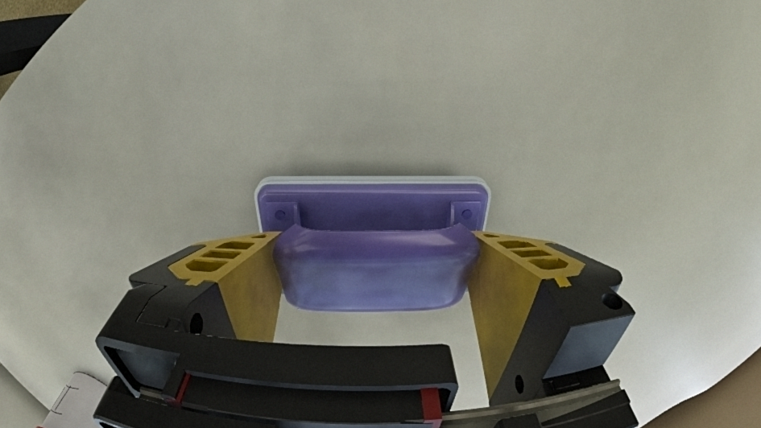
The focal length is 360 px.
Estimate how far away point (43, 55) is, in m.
0.146
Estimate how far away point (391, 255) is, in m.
0.112
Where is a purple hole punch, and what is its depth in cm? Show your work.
Pixel: (365, 258)
Opposite edges: (274, 247), (479, 247)
Size in pixels = 479 - 274 = 205 px
True size ≈ 6.9 cm
Distance = focal length * true size / size in pixels = 360 * 6.9 / 205 = 12.1 cm
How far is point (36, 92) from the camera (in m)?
0.155
